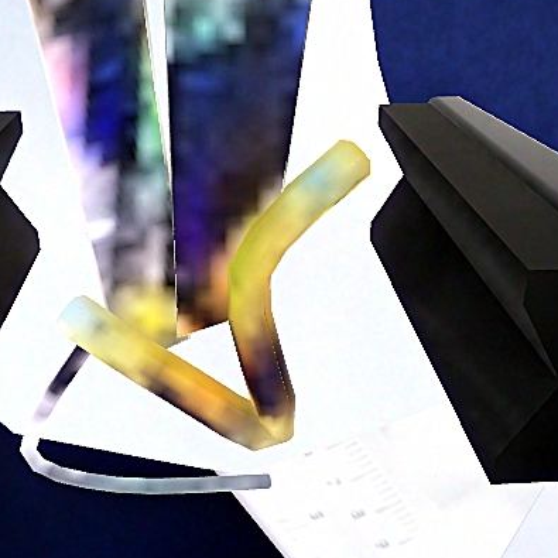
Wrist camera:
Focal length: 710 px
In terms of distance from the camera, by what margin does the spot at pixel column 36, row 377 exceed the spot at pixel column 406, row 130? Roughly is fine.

3 inches

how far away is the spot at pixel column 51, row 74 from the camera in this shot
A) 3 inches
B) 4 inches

B)

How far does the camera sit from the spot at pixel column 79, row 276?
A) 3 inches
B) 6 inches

B)

